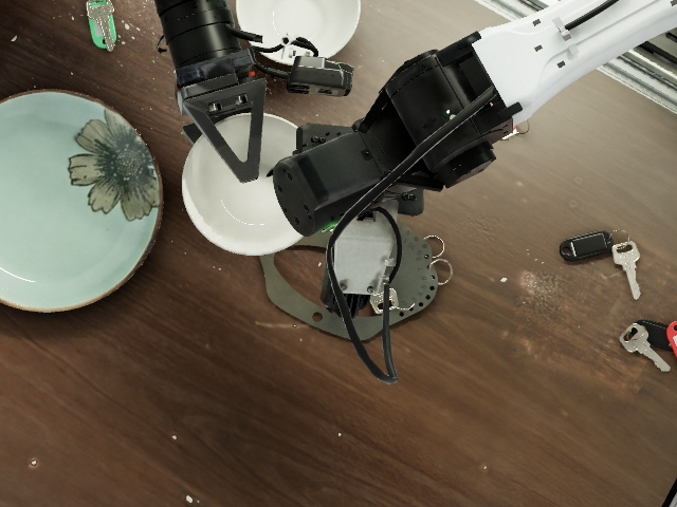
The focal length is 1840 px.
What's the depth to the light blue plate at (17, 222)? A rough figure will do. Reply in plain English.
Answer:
The light blue plate at (17, 222) has a depth from the camera of 5 feet.
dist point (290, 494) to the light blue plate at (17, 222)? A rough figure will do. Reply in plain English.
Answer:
The real-world distance between point (290, 494) and the light blue plate at (17, 222) is approximately 1 foot.
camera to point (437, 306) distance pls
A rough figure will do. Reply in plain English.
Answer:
Along the camera's viewing axis, point (437, 306) is 5 feet out.
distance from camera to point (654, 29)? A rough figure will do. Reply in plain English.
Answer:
The photo places point (654, 29) at a depth of 4 feet.
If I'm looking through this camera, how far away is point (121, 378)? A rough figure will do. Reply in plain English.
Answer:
Along the camera's viewing axis, point (121, 378) is 5 feet out.
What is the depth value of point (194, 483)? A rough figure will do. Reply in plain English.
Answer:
Looking through the camera, point (194, 483) is about 5 feet away.
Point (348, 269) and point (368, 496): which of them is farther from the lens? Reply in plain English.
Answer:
Between point (348, 269) and point (368, 496), the object deeper in the scene is point (368, 496).
